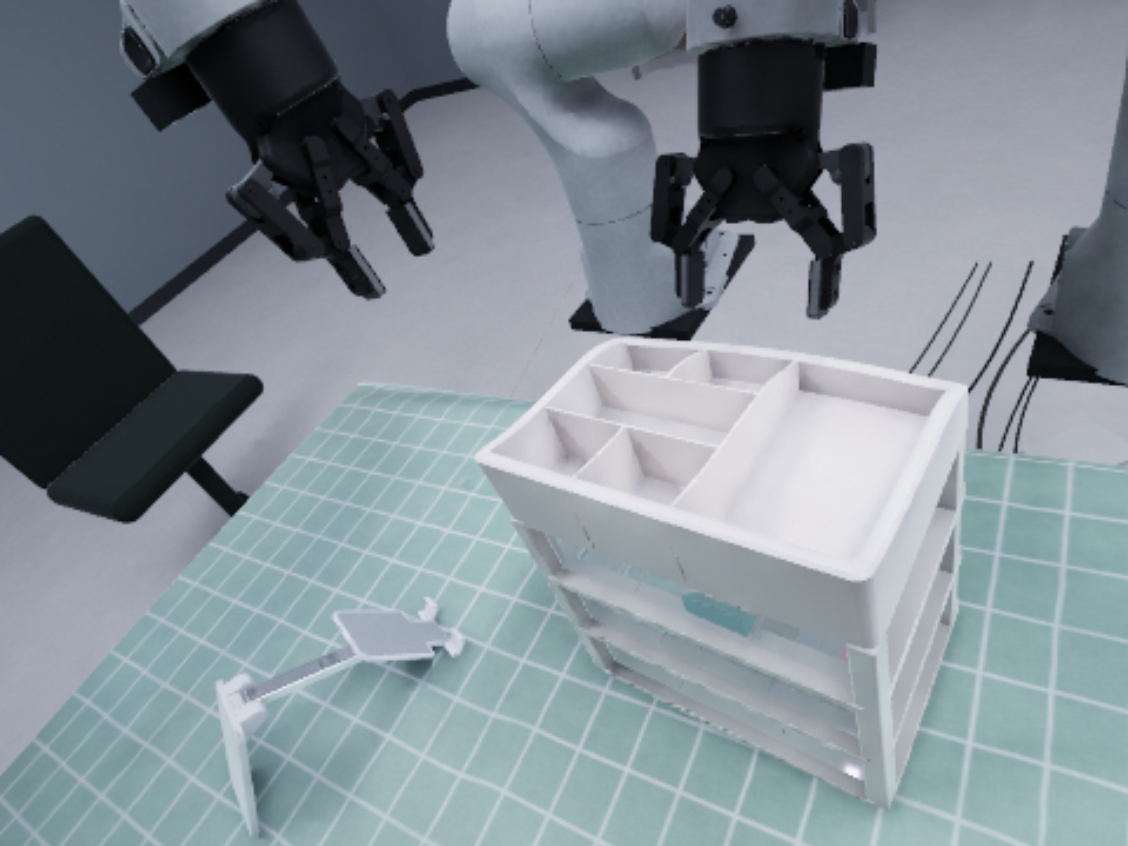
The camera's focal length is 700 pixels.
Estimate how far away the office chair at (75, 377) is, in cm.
156.8
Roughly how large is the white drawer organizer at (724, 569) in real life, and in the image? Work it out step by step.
Real span ≈ 30.4 cm
Edge pixels: (479, 449), (958, 608)
Span in the image = sqrt((958 - 479)^2 + (608 - 449)^2) = 505 px
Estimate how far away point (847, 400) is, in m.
0.404
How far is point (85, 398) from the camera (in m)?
1.655
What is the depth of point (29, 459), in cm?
156.7
